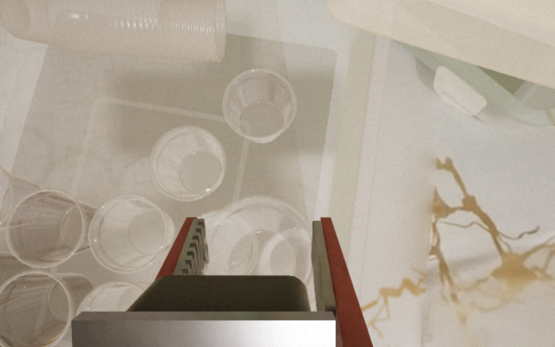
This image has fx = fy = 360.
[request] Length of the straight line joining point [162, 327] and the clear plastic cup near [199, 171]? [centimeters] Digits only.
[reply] 21.3
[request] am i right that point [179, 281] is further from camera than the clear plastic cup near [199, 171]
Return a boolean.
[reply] false
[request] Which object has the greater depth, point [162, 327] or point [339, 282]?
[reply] point [339, 282]
